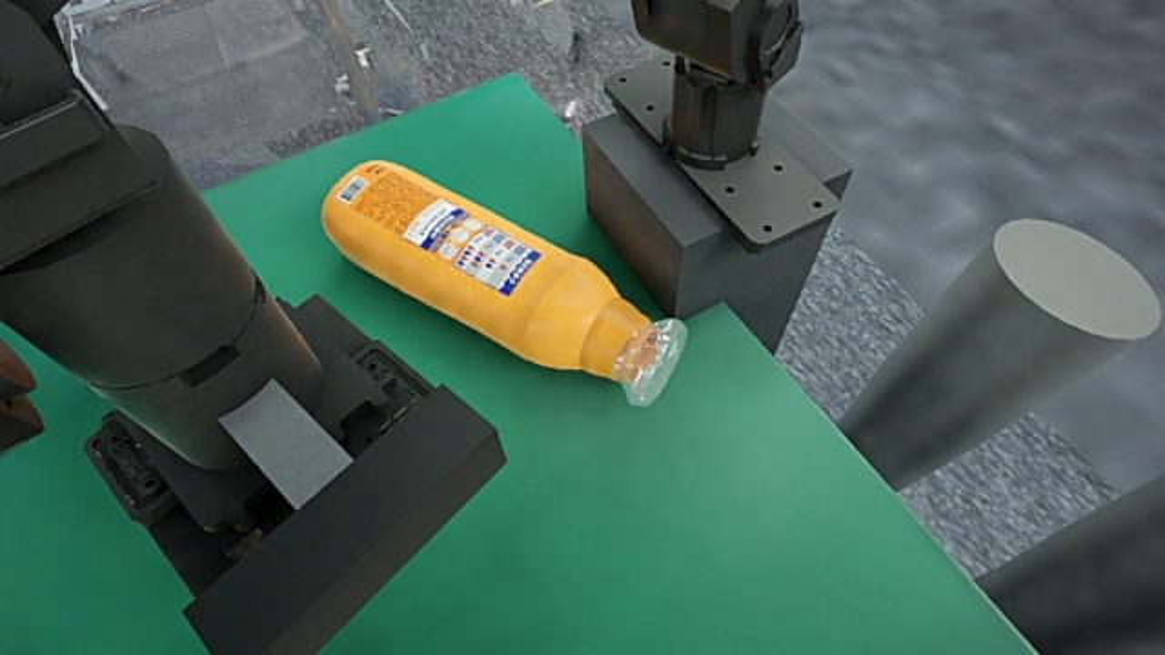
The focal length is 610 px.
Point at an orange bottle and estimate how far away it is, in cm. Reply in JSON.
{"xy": [547, 315], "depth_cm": 39.7}
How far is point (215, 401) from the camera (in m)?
0.187
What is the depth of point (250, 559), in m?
0.165
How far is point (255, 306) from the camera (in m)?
0.190
